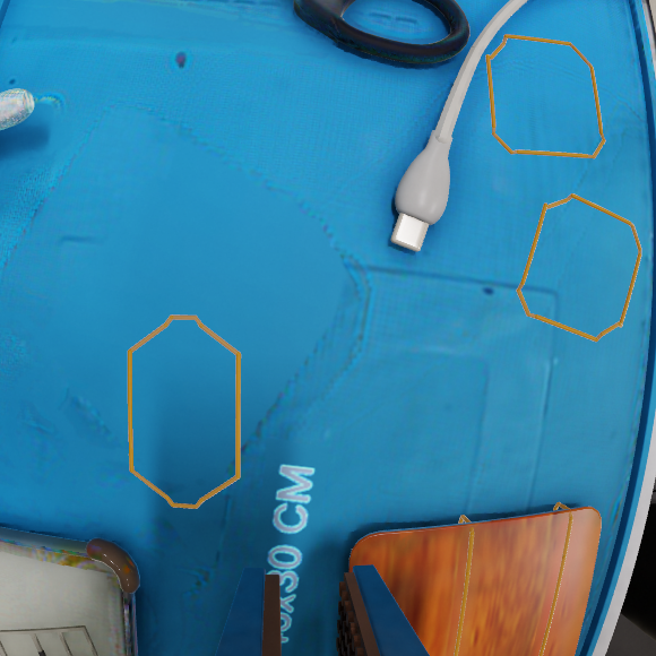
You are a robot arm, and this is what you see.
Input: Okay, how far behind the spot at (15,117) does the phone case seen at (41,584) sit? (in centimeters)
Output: 2.2 centimetres.
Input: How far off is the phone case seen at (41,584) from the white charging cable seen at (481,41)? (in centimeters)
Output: 20.5 centimetres.
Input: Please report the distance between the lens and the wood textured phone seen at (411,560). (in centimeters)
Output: 12.7 centimetres.
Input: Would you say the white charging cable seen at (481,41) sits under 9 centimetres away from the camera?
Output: No.
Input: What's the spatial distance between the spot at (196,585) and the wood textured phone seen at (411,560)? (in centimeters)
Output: 6.0 centimetres.
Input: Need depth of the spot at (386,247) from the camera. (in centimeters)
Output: 13.6 centimetres.
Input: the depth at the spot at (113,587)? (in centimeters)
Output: 12.7 centimetres.
